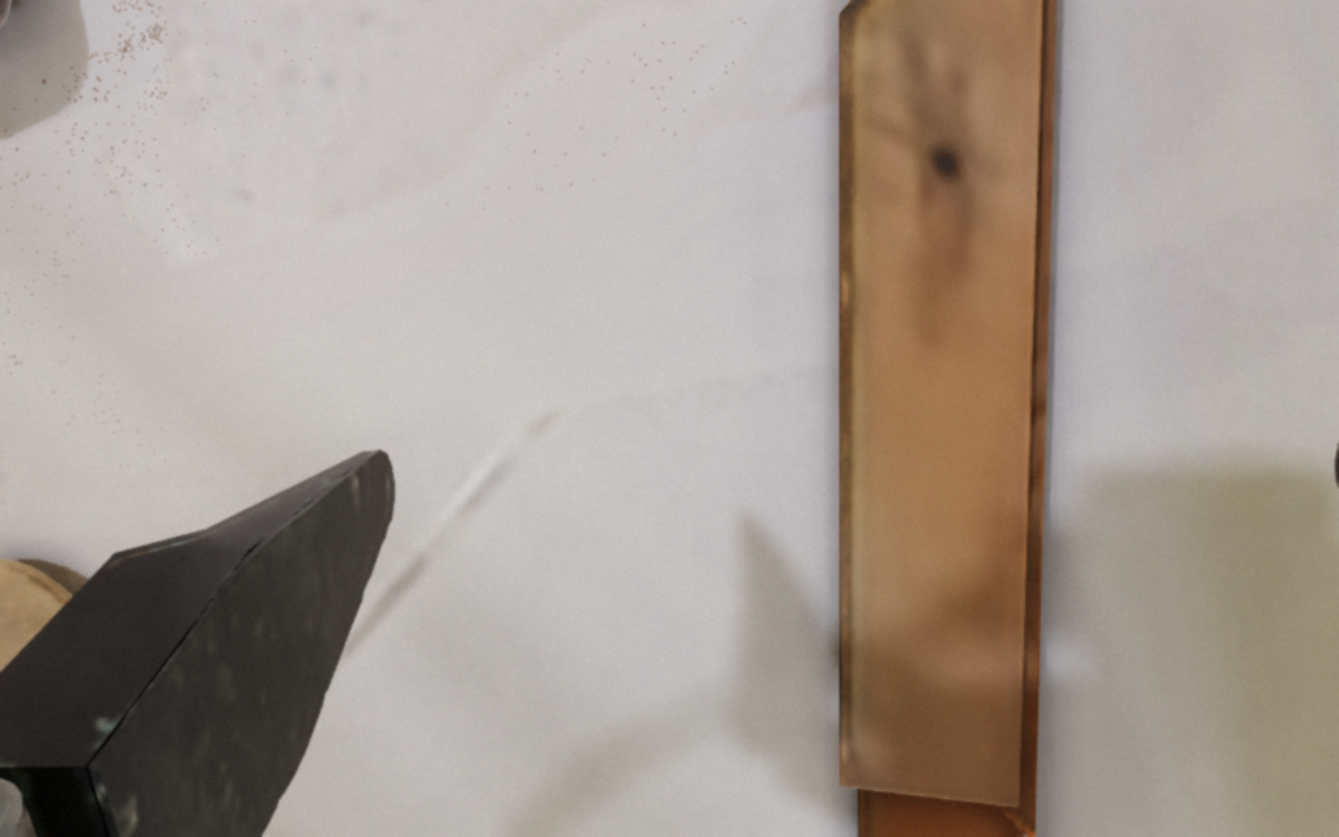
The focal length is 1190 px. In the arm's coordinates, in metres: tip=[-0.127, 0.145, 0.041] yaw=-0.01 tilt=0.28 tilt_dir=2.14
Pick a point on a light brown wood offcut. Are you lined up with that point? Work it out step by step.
Light brown wood offcut: at (919, 406)
Going straight down, the gripper lands at: (880, 337)
Offset right in the image ≈ 0.006 m
Offset up in the image ≈ -0.013 m
Image right, in the arm's axes = (cos(yaw), sin(yaw)) = (cos(-0.01), sin(-0.01)) = (1.000, -0.010)
Image up, in the arm's axes = (-sin(yaw), cos(yaw)) = (0.010, 1.000)
Move = offset right * image right + offset up * image up = 0.006 * (1.000, -0.010) + (-0.013) * (0.010, 1.000) = (0.006, -0.013) m
Target = tip + move = (-0.127, 0.145) + (0.006, -0.013) = (-0.121, 0.132) m
Distance to move = sqrt(0.006^2 + (-0.013)^2) = 0.014 m
Lined up (within 0.02 m)? 0.014 < 0.02, so yes
